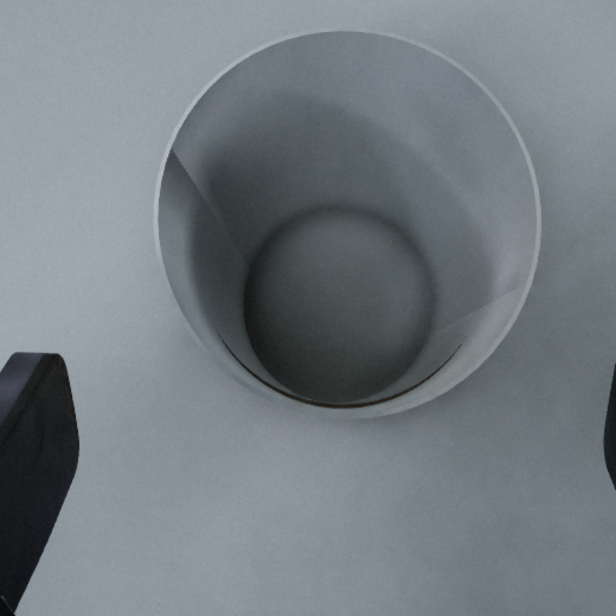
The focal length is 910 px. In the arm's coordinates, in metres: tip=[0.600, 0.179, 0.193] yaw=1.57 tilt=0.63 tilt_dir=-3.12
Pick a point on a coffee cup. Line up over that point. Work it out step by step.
Coffee cup: at (392, 171)
Going straight down, the gripper lands at: (349, 384)
Offset right in the image ≈ 0.011 m
Offset up in the image ≈ 0.053 m
Image right, in the arm's axes = (cos(yaw), sin(yaw)) = (cos(1.57), sin(1.57)) = (0.001, 1.000)
Image up, in the arm's axes = (-sin(yaw), cos(yaw)) = (-1.000, 0.001)
Move = offset right × image right + offset up × image up = 0.011 × (0.001, 1.000) + 0.053 × (-1.000, 0.001) = (-0.053, 0.011) m
Goal = tip + move = (0.600, 0.179) + (-0.053, 0.011) = (0.547, 0.190) m
Length of the move = √((-0.053)² + 0.011²) = 0.054 m
Lined up to begin with (within 0.02 m)? 0.054 ≥ 0.02, so no
